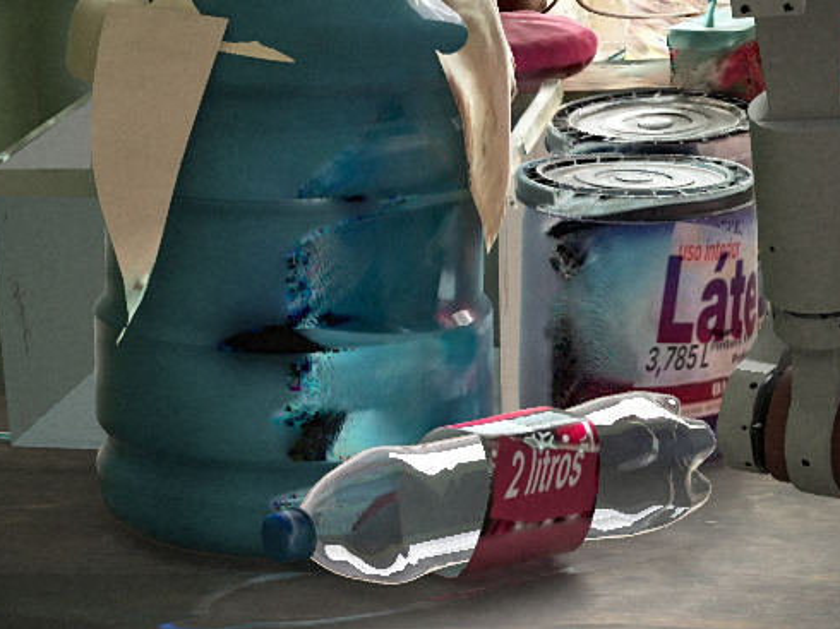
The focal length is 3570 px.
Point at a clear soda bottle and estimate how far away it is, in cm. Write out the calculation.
Location: (450, 497)
Edge pixels: (495, 416), (526, 561)
Apparent size = sqrt((526 - 495)^2 + (561 - 416)^2) = 148 px
Real size: about 9.3 cm
Depth = focal length * real size / apparent size = 3570 * 9.3 / 148 = 224.3 cm
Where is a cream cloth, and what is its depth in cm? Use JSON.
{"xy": [143, 60], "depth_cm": 219.1}
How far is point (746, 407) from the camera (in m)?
2.05
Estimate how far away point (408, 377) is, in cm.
225.2
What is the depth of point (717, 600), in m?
2.19
